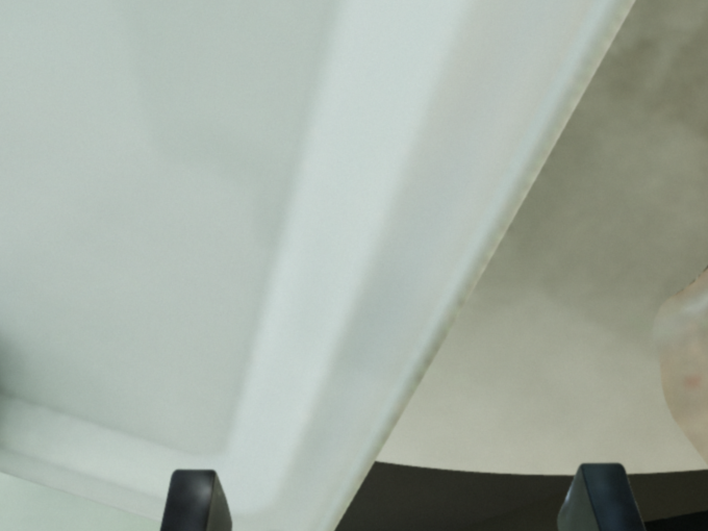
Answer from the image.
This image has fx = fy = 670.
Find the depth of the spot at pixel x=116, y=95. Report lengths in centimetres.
12.8 cm
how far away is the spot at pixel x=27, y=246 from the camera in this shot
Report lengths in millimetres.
162 mm
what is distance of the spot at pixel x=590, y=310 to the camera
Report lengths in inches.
13.4 in
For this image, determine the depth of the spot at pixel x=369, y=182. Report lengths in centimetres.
12.2 cm
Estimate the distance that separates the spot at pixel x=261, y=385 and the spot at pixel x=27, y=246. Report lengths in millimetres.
67 mm
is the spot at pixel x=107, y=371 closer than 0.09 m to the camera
No
